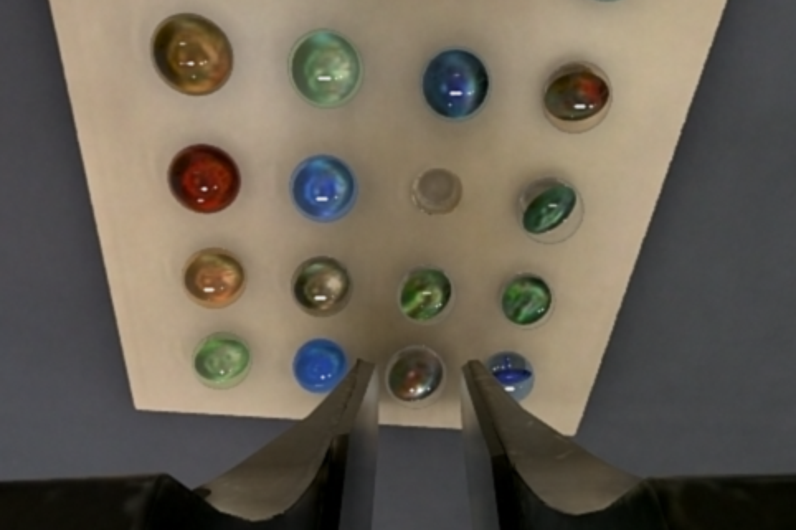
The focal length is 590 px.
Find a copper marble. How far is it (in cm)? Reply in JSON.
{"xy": [208, 281], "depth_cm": 12.8}
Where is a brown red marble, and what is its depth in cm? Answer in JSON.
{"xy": [583, 96], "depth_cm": 11.0}
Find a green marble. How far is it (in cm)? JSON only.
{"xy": [562, 210], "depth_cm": 12.1}
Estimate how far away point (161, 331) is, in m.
0.148
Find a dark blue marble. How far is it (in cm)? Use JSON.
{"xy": [448, 99], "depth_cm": 10.8}
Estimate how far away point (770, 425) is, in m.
0.185
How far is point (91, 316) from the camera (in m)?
0.154
